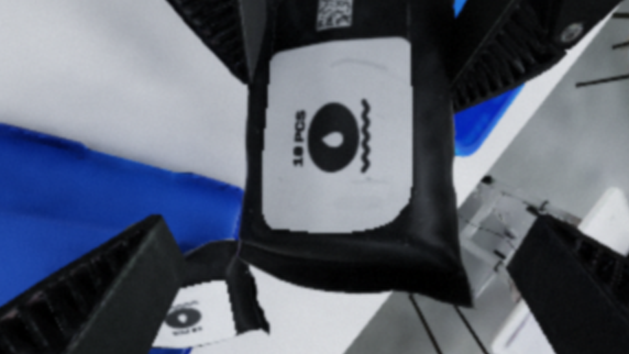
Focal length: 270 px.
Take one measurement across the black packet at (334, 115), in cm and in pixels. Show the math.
Physical size ≈ 7.5 cm
Edges: (245, 119), (452, 111)
Size in the image = √((452 - 245)² + (119 - 111)²) = 207 px
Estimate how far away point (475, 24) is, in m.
0.083
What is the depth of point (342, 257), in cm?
9.5
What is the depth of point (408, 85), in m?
0.086
